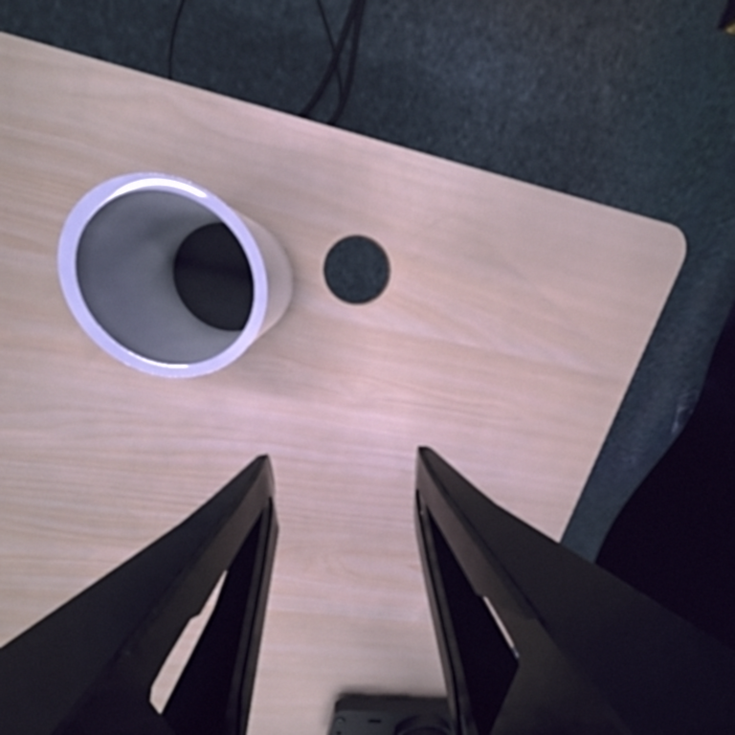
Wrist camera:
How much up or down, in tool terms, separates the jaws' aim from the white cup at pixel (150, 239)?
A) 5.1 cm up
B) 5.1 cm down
A
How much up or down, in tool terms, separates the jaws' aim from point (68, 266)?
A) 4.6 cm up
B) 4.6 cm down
A
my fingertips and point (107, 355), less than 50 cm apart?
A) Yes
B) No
A
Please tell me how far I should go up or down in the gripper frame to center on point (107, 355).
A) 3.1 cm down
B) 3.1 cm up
A
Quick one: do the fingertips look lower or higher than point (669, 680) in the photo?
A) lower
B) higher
B
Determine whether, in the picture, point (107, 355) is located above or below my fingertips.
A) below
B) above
B
